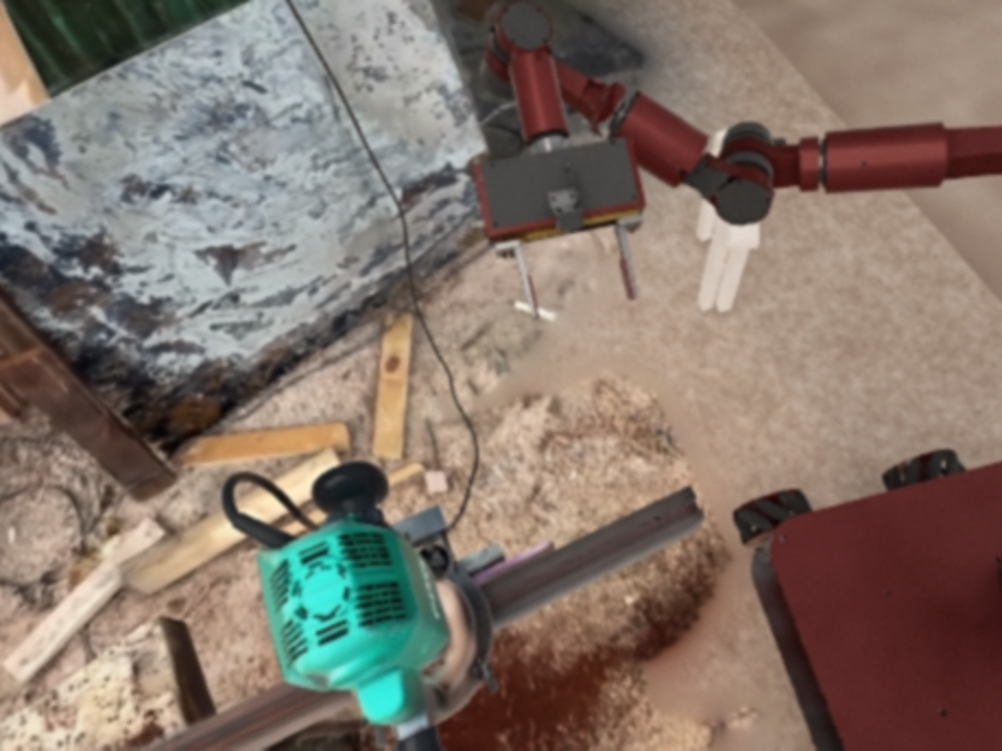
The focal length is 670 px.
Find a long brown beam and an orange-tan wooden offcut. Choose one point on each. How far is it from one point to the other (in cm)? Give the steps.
Long brown beam: at (627, 540), depth: about 73.7 cm
Orange-tan wooden offcut: at (263, 444), depth: about 177.5 cm
Offset across the image: about 87.7 cm
Depth offset = 177.5 - 73.7 = 103.8 cm
Total distance = sqrt(offset across the image^2 + depth offset^2) = sqrt(87.7^2 + 103.8^2) = 135.9 cm
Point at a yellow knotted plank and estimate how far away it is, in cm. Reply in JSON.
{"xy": [389, 380], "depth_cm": 187.5}
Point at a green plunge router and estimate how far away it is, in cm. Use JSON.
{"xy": [383, 603], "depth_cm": 45.3}
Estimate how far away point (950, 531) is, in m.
1.28
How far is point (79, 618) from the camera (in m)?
1.56
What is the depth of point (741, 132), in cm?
83.6
